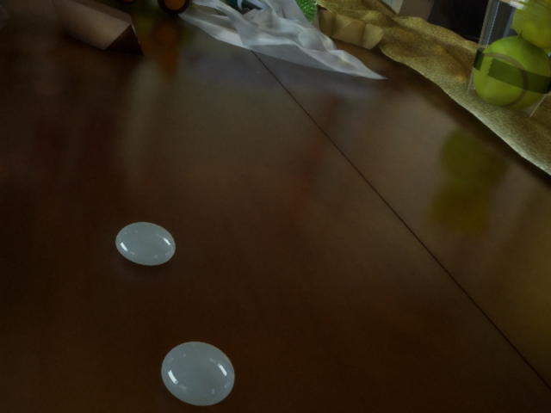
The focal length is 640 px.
Question: How much distance separates the camera from the tan faceted block near <327, 24>? (Unit: centimetres)
Answer: About 69.2 centimetres from the camera.

Question: camera to the white crumpled paper towel near <256, 32> distance pls
(Unit: centimetres)
Answer: About 48.7 centimetres from the camera.

Question: For the log: distance between the spot at <275, 291> and the tan faceted block near <327, 24>? (Unit: centimetres)
Answer: Estimated: 53.2 centimetres.

Question: Who's farther from the camera here, the spot at <3, 409> or the spot at <483, 271>?
Answer: the spot at <483, 271>

Question: Not the pixel distance, the real one: how far is the white crumpled paper towel near <256, 32> from the spot at <449, 243>? (Unit: centimetres)
Answer: They're about 26.3 centimetres apart.

